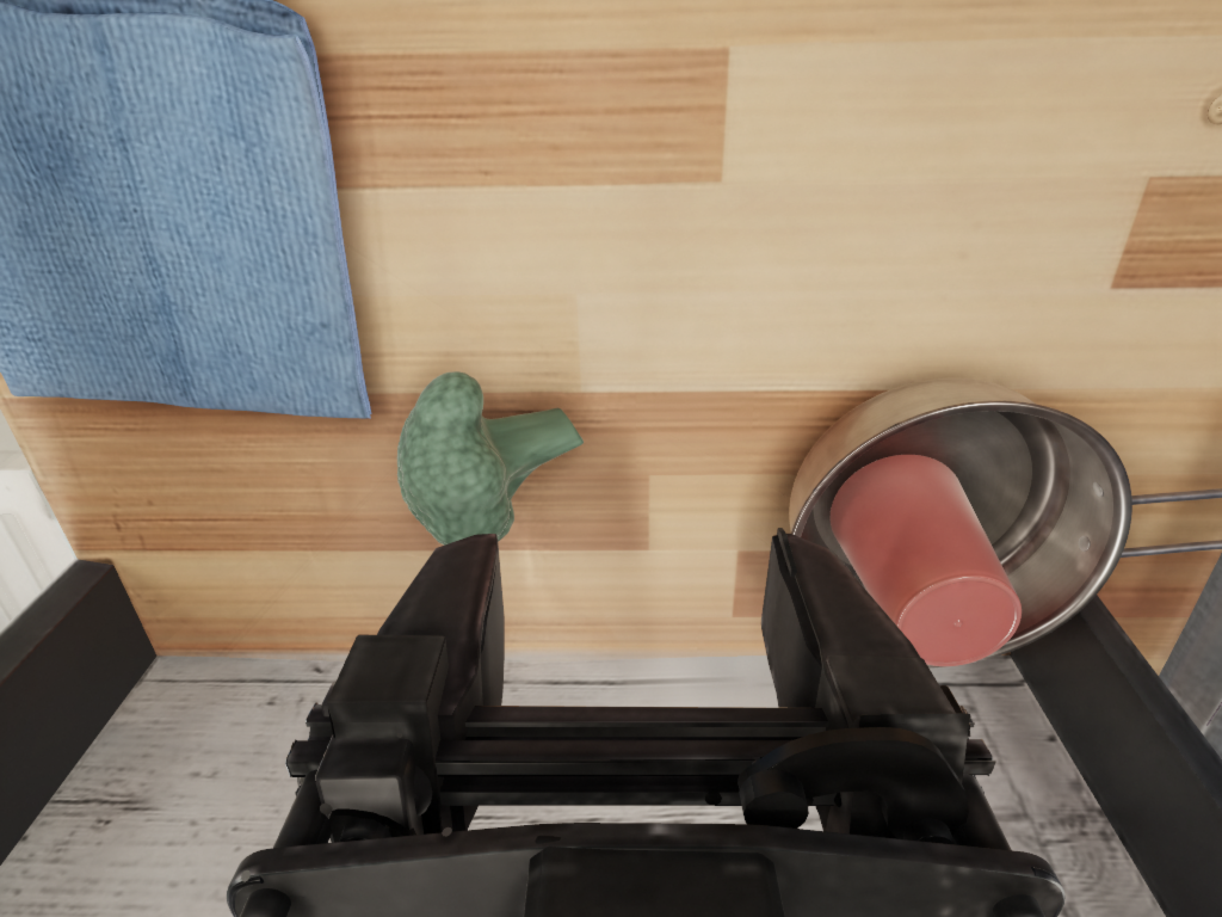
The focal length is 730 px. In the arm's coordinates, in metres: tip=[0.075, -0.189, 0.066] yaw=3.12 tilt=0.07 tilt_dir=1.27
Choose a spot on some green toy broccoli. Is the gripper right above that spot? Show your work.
Green toy broccoli: at (487, 459)
Where the gripper would land: (632, 390)
Gap right in the image ≈ -0.037 m
Gap up in the image ≈ 0.000 m
Image right, in the arm's axes = (cos(yaw), sin(yaw)) = (cos(3.12), sin(3.12)) = (-1.000, 0.022)
Image up, in the arm's axes = (-sin(yaw), cos(yaw)) = (-0.022, -1.000)
Move = gap right × image right + gap up × image up = -0.037 × (-1.000, 0.022) + 0.000 × (-0.022, -1.000) = (0.037, -0.001) m
Target = tip + move = (0.075, -0.189) + (0.037, -0.001) = (0.112, -0.190) m
Distance to move = √(0.037² + (-0.001)²) = 0.037 m
Lined up (within 0.02 m)? 0.037 ≥ 0.02, so no
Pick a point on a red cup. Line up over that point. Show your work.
Red cup: at (900, 545)
Where the gripper would land: (632, 390)
Gap right in the image ≈ 0.075 m
Gap up in the image ≈ -0.028 m
Image right, in the arm's axes = (cos(yaw), sin(yaw)) = (cos(3.12), sin(3.12)) = (-1.000, 0.022)
Image up, in the arm's axes = (-sin(yaw), cos(yaw)) = (-0.022, -1.000)
Move = gap right × image right + gap up × image up = 0.075 × (-1.000, 0.022) + (-0.028) × (-0.022, -1.000) = (-0.074, 0.030) m
Target = tip + move = (0.075, -0.189) + (-0.074, 0.030) = (0.001, -0.159) m
Distance to move = √((-0.074)² + 0.030²) = 0.080 m
Lined up already (within 0.02 m)? 0.080 ≥ 0.02, so no
